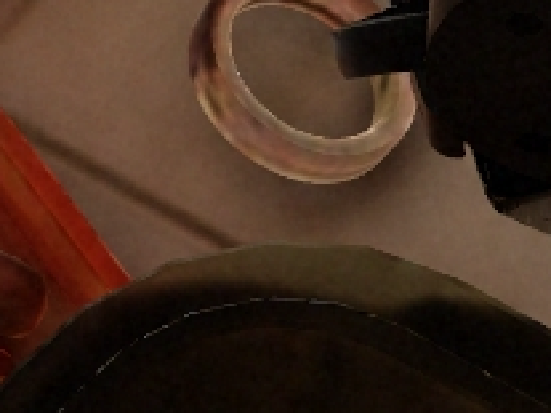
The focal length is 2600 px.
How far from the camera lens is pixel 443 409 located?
0.379 meters

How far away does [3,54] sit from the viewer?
2.194 ft

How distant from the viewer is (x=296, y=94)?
0.650 meters

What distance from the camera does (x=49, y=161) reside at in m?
0.649

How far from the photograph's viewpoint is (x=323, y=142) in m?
0.611

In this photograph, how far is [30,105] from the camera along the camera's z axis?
2.163 ft

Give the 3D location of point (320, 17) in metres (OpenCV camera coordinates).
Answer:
(0.011, -0.047, 0.645)

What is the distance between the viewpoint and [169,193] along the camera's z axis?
640 mm

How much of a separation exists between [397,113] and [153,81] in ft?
0.226

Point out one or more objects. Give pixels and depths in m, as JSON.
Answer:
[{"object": "mottled tape ring", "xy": [339, 166], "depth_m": 0.614}]

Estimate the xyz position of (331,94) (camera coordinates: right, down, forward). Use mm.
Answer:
(14, -28, 649)

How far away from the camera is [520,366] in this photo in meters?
0.378
